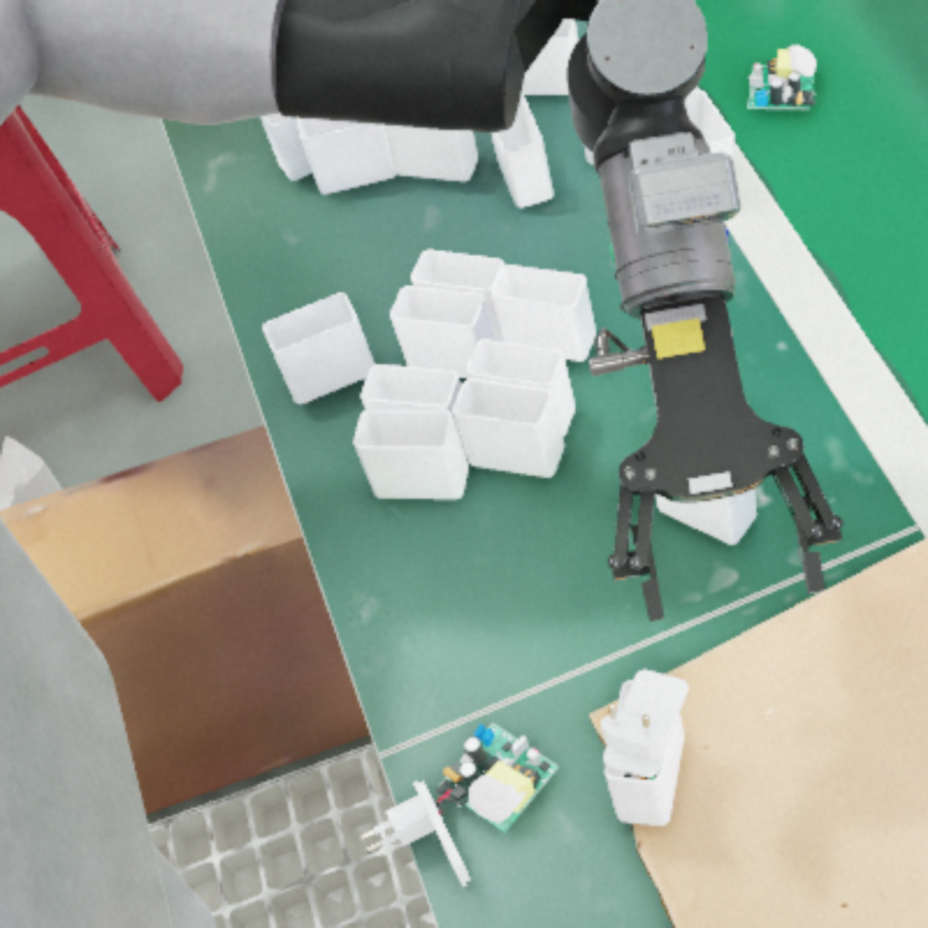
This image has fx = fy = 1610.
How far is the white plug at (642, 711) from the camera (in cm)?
90.7
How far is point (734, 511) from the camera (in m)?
0.972
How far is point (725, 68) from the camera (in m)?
1.277
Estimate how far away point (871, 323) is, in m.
1.106
